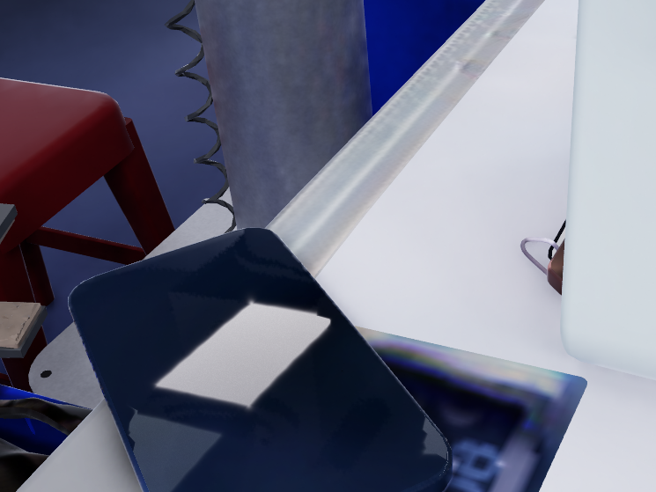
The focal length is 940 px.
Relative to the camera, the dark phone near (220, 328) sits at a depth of 321 millimetres.
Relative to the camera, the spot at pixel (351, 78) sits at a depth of 875 millimetres.
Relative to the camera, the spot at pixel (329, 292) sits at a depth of 345 millimetres.
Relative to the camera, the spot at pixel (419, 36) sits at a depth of 1483 millimetres.
